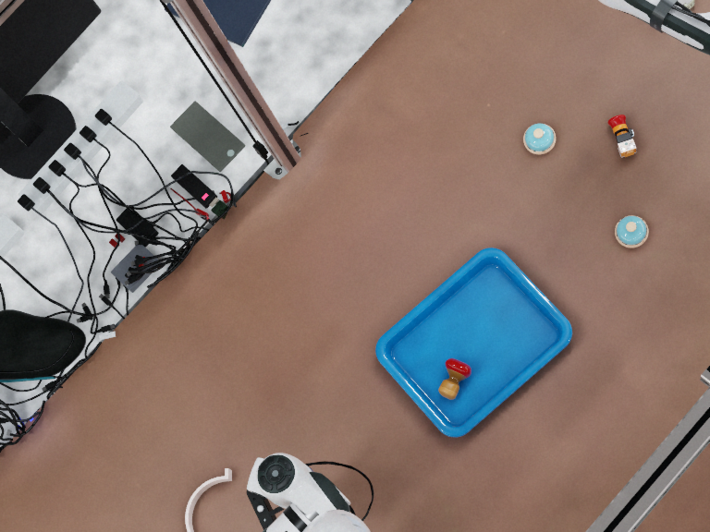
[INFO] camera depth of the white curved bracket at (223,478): 3.22 meters
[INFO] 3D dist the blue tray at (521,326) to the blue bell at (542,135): 0.40 meters
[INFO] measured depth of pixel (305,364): 3.29 meters
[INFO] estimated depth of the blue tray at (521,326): 3.22 meters
